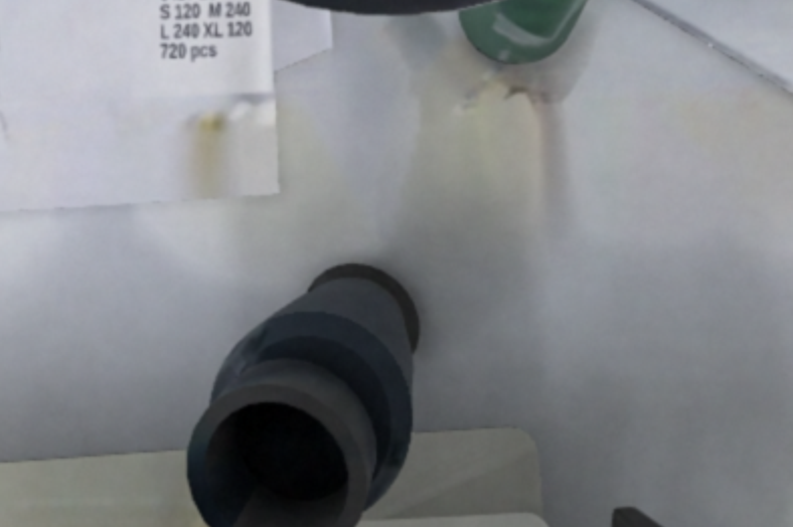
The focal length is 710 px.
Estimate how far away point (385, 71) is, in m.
0.320
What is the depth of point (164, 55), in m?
0.316
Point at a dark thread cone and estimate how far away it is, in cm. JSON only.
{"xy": [353, 338], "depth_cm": 12.8}
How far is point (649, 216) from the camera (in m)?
0.314
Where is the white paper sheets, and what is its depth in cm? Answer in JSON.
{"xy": [125, 81], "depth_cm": 31.3}
